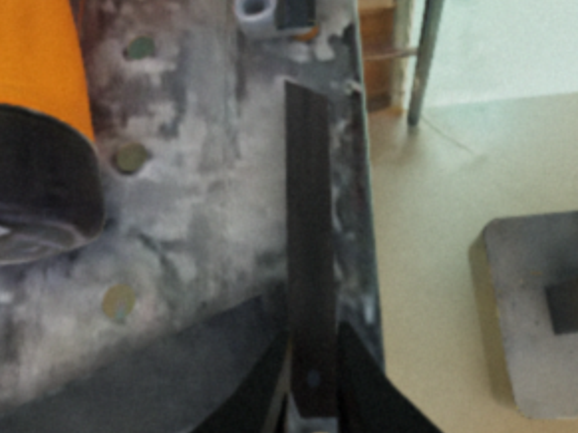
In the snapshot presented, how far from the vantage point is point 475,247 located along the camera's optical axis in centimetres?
114.4

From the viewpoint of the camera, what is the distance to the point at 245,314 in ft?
0.447

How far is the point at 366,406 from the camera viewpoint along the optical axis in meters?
0.066

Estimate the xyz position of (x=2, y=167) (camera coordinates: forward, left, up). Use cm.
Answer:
(12.1, 7.5, 1.2)

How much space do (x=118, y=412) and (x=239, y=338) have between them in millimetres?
41

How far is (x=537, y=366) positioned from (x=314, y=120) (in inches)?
42.20

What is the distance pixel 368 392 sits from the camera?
0.071 m

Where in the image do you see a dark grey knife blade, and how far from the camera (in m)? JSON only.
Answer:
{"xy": [300, 193], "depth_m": 0.128}

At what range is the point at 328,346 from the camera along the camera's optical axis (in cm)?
11.3

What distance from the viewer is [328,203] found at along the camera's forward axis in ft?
0.409

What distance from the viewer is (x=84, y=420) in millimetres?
128

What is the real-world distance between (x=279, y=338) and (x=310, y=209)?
40 millimetres

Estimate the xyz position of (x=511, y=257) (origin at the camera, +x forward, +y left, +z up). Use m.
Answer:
(1.033, -0.580, -0.108)

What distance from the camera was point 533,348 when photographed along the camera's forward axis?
3.129 ft
